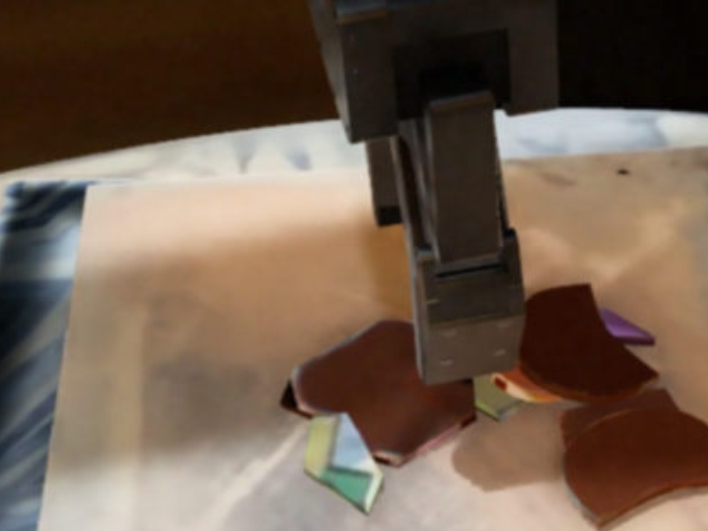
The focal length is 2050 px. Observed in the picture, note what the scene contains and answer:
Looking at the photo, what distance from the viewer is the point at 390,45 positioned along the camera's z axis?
493 millimetres

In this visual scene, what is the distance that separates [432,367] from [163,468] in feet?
0.336

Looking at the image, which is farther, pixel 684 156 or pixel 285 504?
pixel 684 156

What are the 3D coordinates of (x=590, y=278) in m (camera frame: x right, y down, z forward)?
(0.077, 0.004, 0.663)

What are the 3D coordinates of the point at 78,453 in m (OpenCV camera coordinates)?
(-0.084, 0.057, 0.621)

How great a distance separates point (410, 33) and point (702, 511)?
179 mm

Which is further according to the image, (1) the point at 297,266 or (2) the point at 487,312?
(1) the point at 297,266

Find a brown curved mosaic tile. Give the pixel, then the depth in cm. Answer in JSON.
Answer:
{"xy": [549, 350], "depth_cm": 62.2}

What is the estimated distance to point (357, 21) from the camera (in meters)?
0.488

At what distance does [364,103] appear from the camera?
502 mm

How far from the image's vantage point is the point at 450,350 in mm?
547

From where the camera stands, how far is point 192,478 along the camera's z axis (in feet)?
1.998

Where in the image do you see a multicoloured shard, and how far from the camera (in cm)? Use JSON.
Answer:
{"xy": [347, 465], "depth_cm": 60.0}

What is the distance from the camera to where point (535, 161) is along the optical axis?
71.1 centimetres

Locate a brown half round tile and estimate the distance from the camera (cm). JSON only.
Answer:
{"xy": [631, 454], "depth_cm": 59.2}

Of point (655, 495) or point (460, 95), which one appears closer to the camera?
point (460, 95)

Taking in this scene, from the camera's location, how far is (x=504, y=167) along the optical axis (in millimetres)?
711

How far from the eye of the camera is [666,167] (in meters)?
0.704

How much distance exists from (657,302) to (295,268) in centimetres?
11.9
